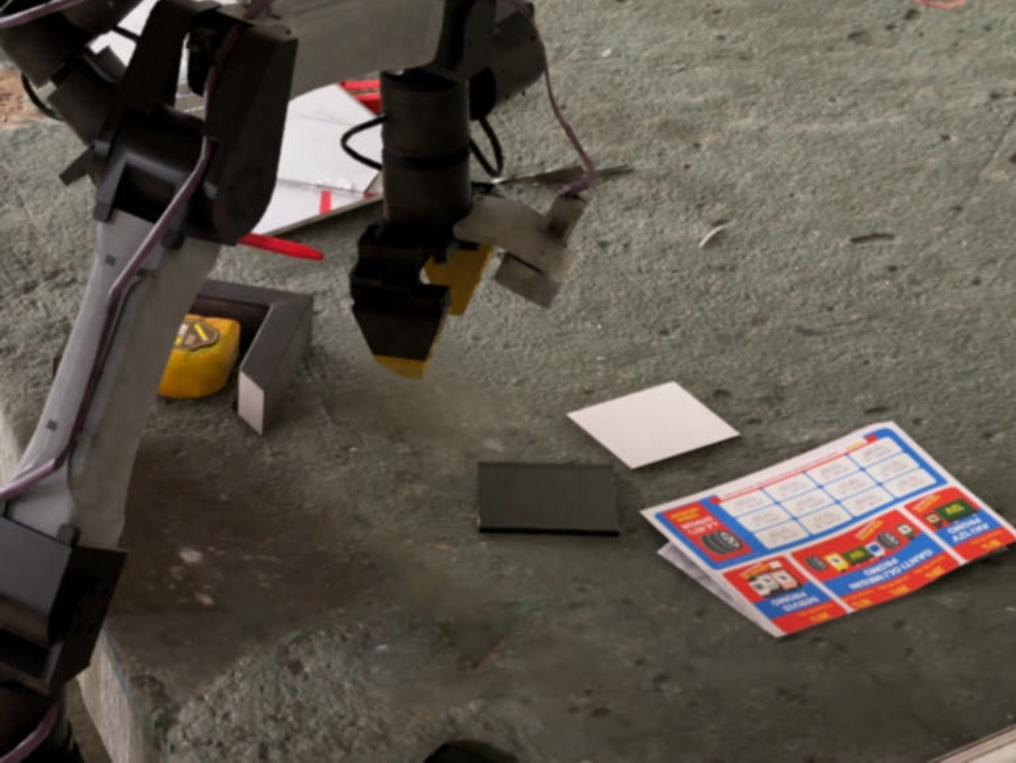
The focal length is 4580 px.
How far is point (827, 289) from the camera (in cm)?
334.6
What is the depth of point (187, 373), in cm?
312.9
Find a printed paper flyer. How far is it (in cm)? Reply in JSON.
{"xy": [861, 523], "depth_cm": 305.8}
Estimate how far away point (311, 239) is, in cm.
335.3
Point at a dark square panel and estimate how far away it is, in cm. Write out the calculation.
Pixel: (584, 502)
Edge pixels: (477, 497), (616, 500)
Apparent span = √((616 − 477)² + (500 − 497)²) = 139 px
True span ≈ 9.3 cm
Depth = focal length × true span ÷ apparent span = 4580 × 9.3 ÷ 139 = 306.4 cm
